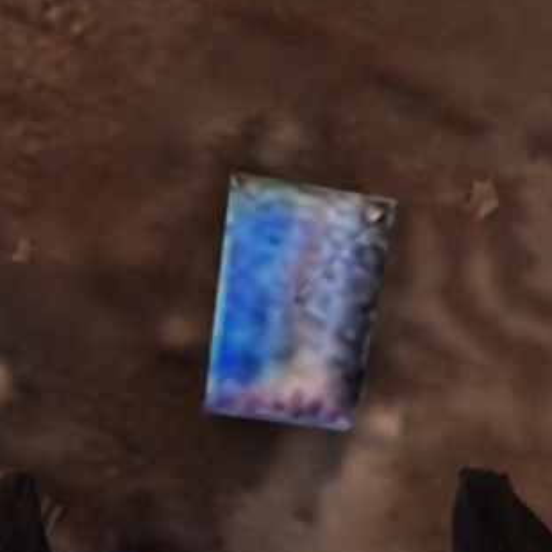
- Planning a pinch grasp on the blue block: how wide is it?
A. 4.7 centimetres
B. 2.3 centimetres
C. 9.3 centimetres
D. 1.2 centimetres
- B. 2.3 centimetres
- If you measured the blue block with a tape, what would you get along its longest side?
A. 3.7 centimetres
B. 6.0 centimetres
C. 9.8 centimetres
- A. 3.7 centimetres
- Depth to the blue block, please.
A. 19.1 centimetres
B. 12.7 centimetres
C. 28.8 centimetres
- B. 12.7 centimetres
